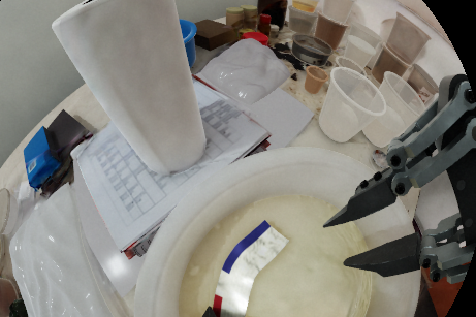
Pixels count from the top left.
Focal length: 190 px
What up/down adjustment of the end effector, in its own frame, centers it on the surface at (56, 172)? 13 cm up
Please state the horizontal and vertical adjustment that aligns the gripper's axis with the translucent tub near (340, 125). 21 cm to the right / 21 cm up
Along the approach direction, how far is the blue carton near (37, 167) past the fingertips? 10 cm
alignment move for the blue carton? 32 cm to the left / 14 cm up
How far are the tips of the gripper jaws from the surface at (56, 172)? 33 cm
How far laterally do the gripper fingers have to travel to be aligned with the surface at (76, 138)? 25 cm to the left
